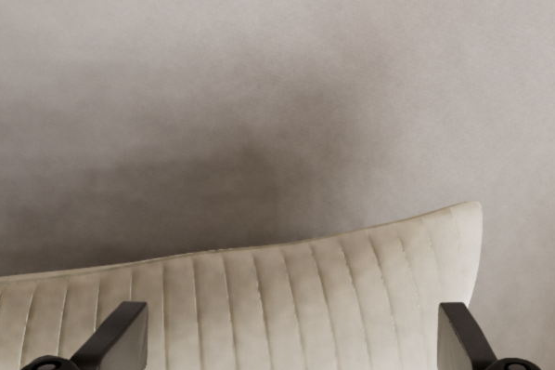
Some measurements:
Would the gripper still be short of point (66, 355) after advancing 4 centimetres in the direction it points?
No
Give the horizontal offset in the image from the fingertips to point (194, 369). Tell me briefly.
3.8 centimetres to the left to line up with point (194, 369).
How far sideways must you move the gripper to be aligned with point (66, 355)? Tell me briefly.
Probably 8.4 centimetres to the left.
